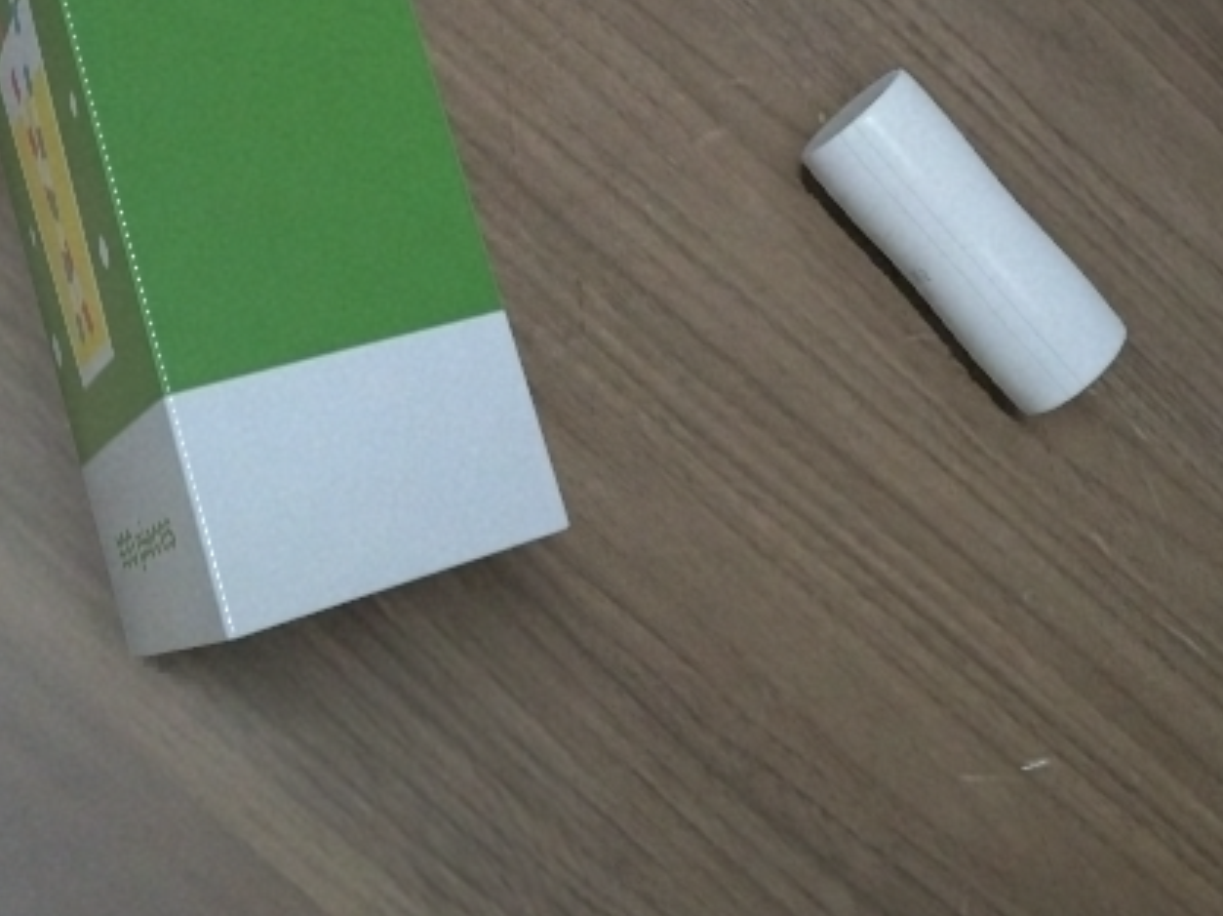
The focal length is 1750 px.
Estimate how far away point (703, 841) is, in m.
0.350
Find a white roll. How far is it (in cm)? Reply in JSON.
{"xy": [1007, 326], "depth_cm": 38.4}
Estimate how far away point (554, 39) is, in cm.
38.3
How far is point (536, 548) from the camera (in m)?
0.351
